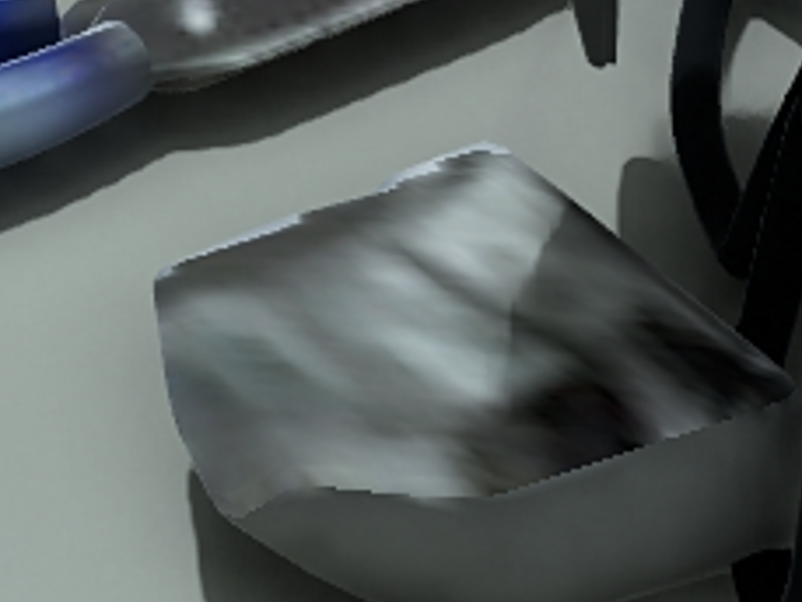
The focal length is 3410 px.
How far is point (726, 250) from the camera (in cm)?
34.3
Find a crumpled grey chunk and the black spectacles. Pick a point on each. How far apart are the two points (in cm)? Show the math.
Crumpled grey chunk: at (583, 435), depth ~ 30.0 cm
Black spectacles: at (800, 176), depth ~ 33.8 cm
Offset across the image ~ 3.1 cm
Depth offset = 33.8 - 30.0 = 3.8 cm
Straight-line distance = sqrt(offset across the image**2 + depth offset**2) = sqrt(3.1**2 + 3.8**2) = 4.9 cm
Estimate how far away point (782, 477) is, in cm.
30.6
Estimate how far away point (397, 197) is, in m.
0.33
